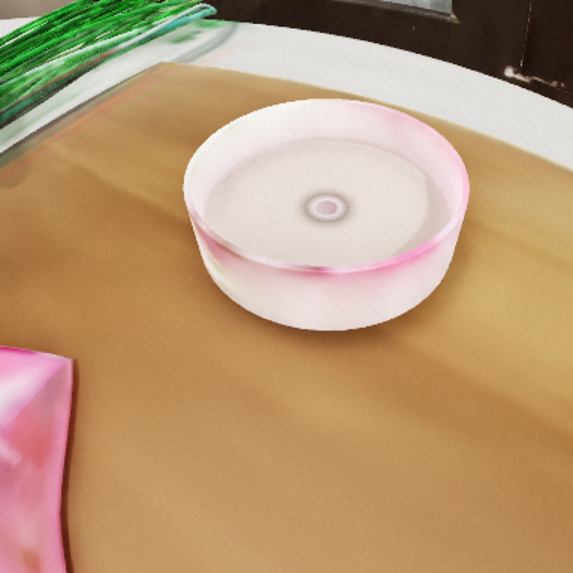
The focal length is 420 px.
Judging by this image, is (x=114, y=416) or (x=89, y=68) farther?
(x=89, y=68)

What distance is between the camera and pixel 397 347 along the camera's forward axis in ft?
0.224

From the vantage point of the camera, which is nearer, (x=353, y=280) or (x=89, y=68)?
(x=353, y=280)

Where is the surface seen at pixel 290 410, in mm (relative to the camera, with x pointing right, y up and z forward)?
(1, -19, 63)

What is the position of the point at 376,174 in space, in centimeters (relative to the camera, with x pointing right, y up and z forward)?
(2.0, 2.4, 8.8)

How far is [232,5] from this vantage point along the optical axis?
2.613 ft

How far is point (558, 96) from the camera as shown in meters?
0.540

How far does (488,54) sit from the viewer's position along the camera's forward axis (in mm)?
571

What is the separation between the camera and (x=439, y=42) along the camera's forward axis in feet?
2.003

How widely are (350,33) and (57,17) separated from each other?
638 mm

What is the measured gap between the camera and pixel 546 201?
0.285 feet

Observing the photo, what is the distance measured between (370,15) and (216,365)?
78.2 centimetres

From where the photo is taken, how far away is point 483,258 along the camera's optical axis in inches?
3.08

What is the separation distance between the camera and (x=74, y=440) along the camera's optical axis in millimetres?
60

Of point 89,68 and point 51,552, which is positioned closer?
point 51,552

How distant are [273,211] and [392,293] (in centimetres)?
3.1

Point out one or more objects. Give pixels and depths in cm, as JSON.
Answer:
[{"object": "shallow round container", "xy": [379, 231], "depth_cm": 7.7}]

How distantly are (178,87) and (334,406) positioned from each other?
0.126 m
